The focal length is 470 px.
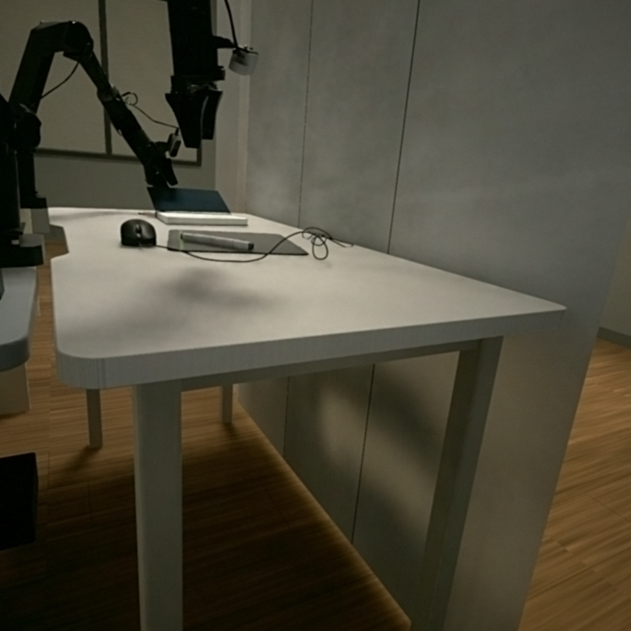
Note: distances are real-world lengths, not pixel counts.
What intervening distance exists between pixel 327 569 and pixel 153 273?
2.791ft

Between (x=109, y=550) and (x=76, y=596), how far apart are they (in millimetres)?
130

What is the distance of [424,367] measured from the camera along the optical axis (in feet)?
2.906

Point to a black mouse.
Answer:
(132, 234)

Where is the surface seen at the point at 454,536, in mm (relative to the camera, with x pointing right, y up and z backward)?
(213, -339, -719)

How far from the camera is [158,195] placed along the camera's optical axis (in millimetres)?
1310

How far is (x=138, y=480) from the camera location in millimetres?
447

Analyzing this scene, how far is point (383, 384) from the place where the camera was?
1003 millimetres

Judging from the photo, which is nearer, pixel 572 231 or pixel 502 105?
pixel 572 231

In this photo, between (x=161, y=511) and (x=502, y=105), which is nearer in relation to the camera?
(x=161, y=511)

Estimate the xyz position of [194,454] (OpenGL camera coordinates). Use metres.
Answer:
(-0.391, -0.447, -1.501)

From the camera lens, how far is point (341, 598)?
102.8 centimetres

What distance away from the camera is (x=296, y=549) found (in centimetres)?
115.3

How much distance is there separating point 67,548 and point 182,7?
45.12 inches

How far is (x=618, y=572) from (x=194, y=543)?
1056mm

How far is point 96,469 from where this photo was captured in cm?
138.8

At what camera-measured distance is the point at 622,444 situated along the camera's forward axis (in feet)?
5.872

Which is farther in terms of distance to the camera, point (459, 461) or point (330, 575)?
point (330, 575)

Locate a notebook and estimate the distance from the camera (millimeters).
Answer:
[162,197], 1307 millimeters
